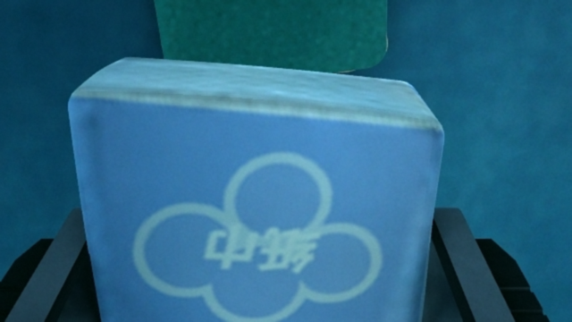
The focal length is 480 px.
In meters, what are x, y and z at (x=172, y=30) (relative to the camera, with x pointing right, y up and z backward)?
(-0.032, 0.037, -0.136)

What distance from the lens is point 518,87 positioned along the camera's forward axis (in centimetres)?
17.5

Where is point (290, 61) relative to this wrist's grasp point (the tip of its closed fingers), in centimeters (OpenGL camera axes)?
(0.5, 4.7, -5.5)

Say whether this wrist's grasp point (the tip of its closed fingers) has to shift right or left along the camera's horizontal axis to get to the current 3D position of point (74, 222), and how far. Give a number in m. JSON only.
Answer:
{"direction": "left", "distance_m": 0.030}

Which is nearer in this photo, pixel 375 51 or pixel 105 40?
pixel 375 51

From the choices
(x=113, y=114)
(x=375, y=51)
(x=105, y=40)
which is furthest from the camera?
(x=105, y=40)

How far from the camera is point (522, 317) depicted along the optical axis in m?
0.065

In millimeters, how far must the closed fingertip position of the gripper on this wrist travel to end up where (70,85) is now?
126

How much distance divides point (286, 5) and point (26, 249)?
150mm

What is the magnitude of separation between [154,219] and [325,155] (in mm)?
26

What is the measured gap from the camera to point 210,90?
6.3cm

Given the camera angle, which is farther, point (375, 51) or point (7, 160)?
point (7, 160)

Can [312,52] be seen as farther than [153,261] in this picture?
Yes

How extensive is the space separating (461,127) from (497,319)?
0.130 meters

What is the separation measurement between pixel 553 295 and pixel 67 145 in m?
0.212

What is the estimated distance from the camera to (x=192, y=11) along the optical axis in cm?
13.4

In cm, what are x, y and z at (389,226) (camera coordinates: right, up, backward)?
(1.5, -0.9, -6.8)

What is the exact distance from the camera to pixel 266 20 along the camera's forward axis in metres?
0.135

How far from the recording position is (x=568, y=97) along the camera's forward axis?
176 mm

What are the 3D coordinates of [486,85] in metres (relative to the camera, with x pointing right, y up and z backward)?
(0.073, 0.028, -0.174)

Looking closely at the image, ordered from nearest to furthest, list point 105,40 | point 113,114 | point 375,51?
1. point 113,114
2. point 375,51
3. point 105,40

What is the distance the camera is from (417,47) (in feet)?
0.556

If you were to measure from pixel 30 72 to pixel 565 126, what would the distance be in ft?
0.653

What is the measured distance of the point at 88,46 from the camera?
0.169 meters

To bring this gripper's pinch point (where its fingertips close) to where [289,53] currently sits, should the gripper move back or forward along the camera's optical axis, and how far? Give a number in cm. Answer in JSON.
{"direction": "forward", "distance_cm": 5.4}

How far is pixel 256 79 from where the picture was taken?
0.071 metres
